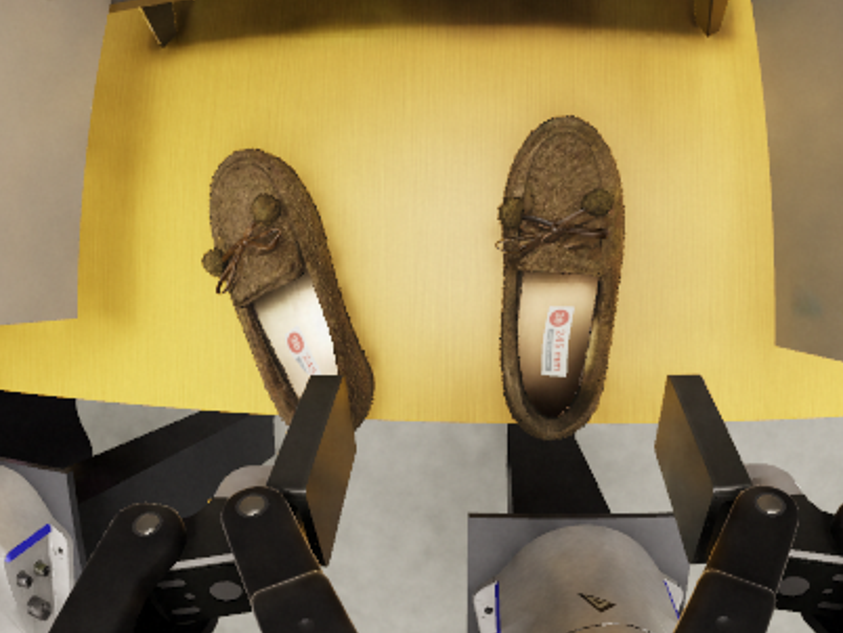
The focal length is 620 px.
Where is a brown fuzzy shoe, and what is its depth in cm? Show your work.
Location: (544, 351)
Edge pixels: (559, 115), (559, 438)
Span in the image = 438 - 115 = 323 px
True span: about 24.0 cm
Distance = focal length * true span / span in the image = 620 * 24.0 / 323 = 46.1 cm
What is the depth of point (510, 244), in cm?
45.2
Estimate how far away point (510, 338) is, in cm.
44.4
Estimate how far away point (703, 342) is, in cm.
51.2
